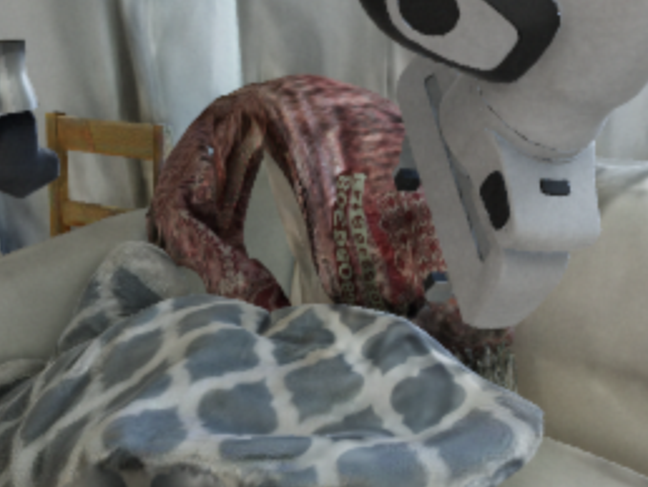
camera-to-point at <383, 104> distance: 123.2cm
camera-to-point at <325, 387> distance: 96.4cm
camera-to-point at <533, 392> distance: 108.1cm
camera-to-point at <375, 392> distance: 95.4cm
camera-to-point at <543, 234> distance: 50.4cm
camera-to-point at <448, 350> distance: 107.1cm
